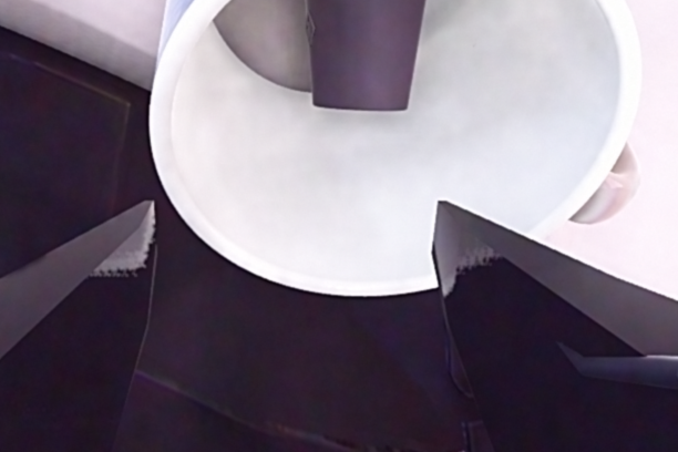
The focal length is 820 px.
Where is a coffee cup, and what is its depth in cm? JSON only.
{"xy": [352, 187], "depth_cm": 18.5}
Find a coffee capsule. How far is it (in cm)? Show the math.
Pixel: (346, 0)
Endpoints: (305, 27), (421, 27)
Size in the image = 421 - 305 = 116 px
True size: about 2.5 cm
Depth = focal length * true size / size in the image = 820 * 2.5 / 116 = 17.7 cm
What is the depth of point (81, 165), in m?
0.209
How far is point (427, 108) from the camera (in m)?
0.198
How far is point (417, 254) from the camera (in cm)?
16.9
